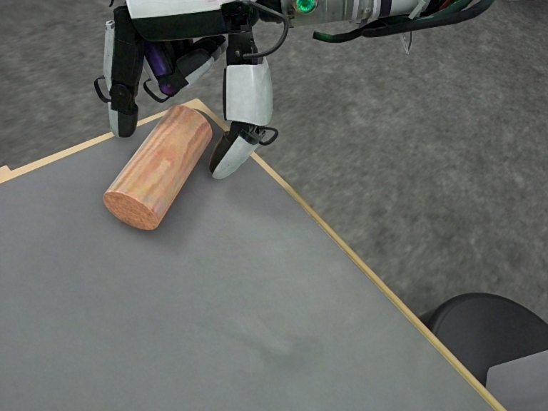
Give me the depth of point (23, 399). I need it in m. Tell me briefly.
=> Around 0.243 meters.
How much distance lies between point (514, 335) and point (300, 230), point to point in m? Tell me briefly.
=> Around 0.911 meters.
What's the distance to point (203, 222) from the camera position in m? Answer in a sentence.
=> The camera is 0.335 meters from point (203, 222).
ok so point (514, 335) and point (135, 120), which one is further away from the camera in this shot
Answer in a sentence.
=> Point (514, 335) is the farther one.
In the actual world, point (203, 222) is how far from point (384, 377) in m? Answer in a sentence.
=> I'd say 0.187 meters.
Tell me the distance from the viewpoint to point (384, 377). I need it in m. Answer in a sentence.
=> Point (384, 377) sits about 0.299 meters away.
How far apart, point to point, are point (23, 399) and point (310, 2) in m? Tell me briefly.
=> Just about 0.307 meters.
